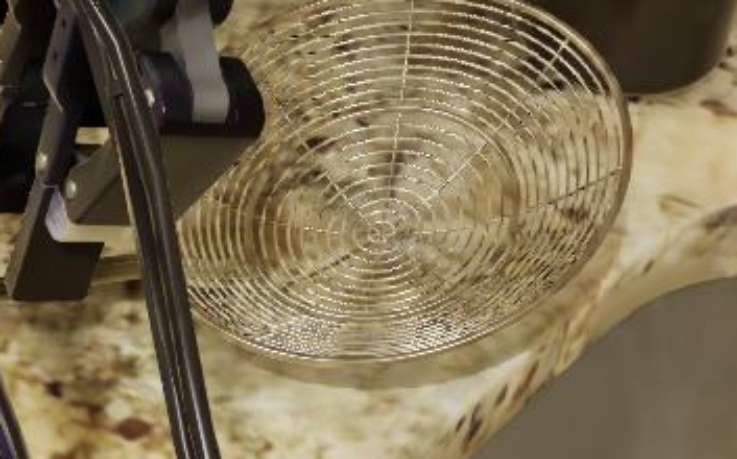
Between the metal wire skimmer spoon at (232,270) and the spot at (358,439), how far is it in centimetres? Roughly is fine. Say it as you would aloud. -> seven centimetres
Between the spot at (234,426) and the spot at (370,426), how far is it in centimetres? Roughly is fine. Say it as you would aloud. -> four centimetres
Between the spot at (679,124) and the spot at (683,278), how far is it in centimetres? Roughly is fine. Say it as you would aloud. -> five centimetres
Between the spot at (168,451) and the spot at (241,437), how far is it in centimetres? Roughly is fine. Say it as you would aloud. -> two centimetres
